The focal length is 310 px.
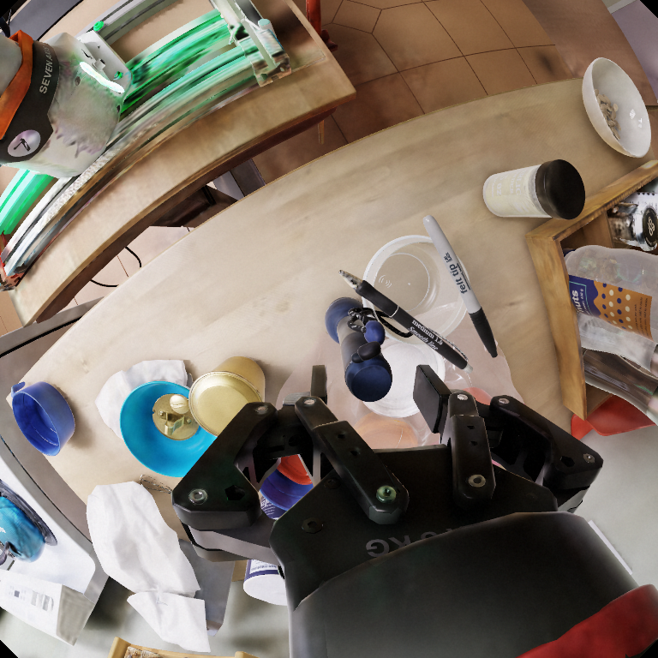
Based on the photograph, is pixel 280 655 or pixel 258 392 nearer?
pixel 258 392

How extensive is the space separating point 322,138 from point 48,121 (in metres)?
0.69

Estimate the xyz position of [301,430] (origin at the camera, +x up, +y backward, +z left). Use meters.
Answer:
(-0.039, -0.115, 0.011)

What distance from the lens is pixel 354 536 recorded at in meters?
0.06

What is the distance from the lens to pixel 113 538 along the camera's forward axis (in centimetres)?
29.7

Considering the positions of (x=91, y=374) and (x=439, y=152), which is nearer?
(x=439, y=152)

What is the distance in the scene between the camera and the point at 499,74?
3.100 feet

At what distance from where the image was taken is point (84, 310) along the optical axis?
84.6 centimetres

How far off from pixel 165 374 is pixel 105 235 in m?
0.20

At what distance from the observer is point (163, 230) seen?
1108mm

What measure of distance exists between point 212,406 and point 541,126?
0.48 m

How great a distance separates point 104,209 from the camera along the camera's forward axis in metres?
0.31

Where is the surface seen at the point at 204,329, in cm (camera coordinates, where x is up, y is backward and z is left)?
(0.0, -31.2, 13.2)

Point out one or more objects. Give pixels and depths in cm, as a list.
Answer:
- gold cup [243,364]: 29.5 cm
- white bowl [594,110]: 21.3 cm
- dark blue flashlight [365,362]: 16.6 cm
- black pen [456,359]: 24.7 cm

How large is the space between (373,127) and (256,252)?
1055mm

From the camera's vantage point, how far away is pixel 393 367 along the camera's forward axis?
0.33 m

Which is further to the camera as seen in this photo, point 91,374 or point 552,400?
point 552,400

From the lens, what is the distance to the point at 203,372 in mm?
326
